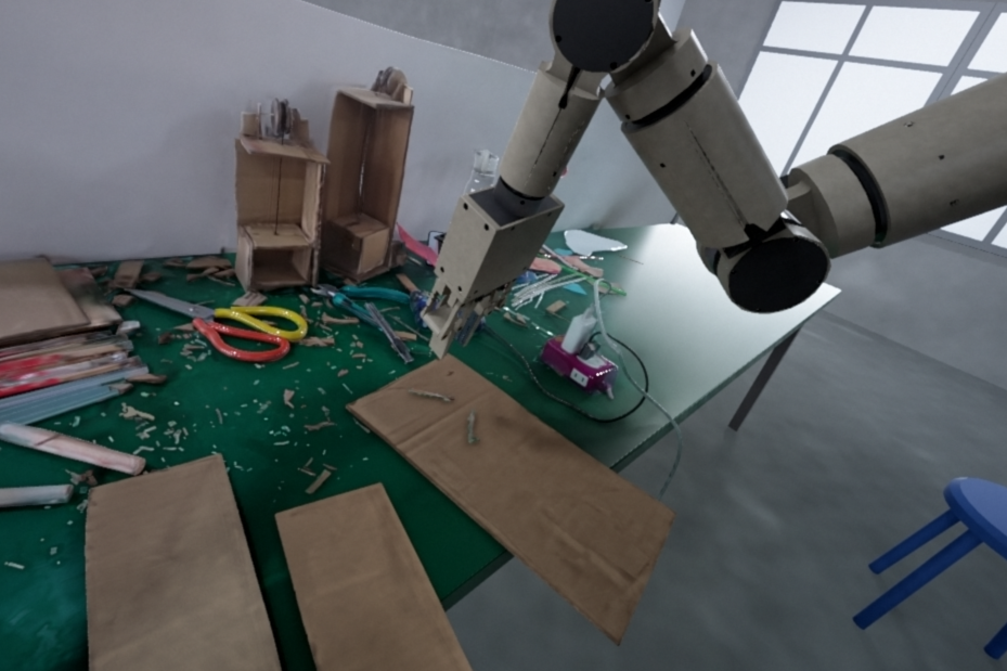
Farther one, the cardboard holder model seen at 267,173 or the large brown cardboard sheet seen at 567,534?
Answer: the cardboard holder model
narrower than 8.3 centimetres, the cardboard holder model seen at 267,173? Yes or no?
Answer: no
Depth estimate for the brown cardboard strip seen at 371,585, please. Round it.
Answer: 34 centimetres
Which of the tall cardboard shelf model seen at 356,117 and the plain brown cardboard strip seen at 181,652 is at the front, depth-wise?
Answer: the plain brown cardboard strip
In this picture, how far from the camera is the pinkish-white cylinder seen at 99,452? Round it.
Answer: 38 centimetres
